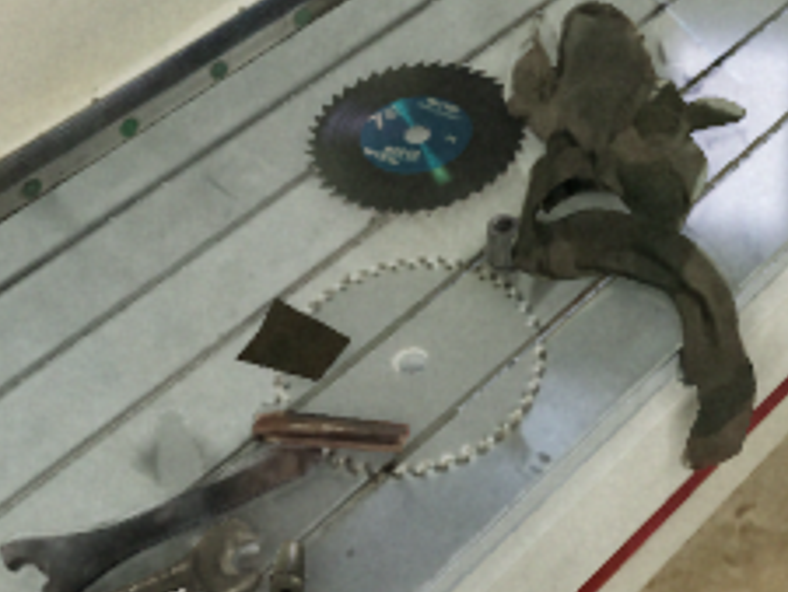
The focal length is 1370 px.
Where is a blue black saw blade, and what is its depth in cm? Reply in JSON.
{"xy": [464, 138], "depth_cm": 115.2}
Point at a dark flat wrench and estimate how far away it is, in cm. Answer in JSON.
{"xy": [82, 565], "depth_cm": 89.3}
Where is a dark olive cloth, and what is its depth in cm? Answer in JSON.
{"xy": [604, 96], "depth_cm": 110.8}
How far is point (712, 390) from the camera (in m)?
1.027
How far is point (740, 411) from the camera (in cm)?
107.5
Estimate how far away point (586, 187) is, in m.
1.098
